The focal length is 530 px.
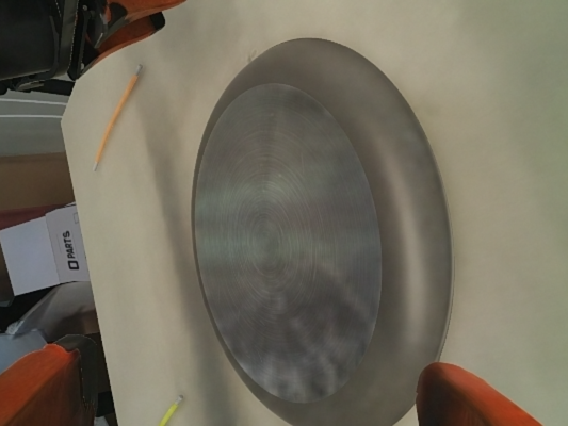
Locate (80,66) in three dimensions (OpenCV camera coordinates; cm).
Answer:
(-11.8, -8.5, 30.1)

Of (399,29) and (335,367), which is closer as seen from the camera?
(399,29)

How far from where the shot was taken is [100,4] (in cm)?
27.3

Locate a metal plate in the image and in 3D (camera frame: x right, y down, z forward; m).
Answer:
(307, 263), at (0.013, 0.029, 0.303)

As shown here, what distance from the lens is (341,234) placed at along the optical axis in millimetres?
277

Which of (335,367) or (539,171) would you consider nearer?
(539,171)

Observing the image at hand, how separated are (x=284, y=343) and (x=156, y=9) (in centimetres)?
21.7

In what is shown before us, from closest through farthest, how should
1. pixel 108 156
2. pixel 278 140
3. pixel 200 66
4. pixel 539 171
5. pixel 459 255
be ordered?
pixel 539 171 < pixel 459 255 < pixel 278 140 < pixel 200 66 < pixel 108 156

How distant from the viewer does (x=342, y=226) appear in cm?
27.6

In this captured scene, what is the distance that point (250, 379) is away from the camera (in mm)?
364

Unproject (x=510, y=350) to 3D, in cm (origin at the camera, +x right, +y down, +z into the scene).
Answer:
(9.5, 5.8, 22.5)

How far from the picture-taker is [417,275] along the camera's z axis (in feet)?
0.806

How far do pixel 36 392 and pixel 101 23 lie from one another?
0.763 feet

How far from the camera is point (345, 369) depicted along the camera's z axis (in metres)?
0.283

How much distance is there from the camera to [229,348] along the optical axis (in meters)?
0.385

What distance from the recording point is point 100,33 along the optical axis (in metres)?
0.279

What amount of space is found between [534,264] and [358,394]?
0.380ft
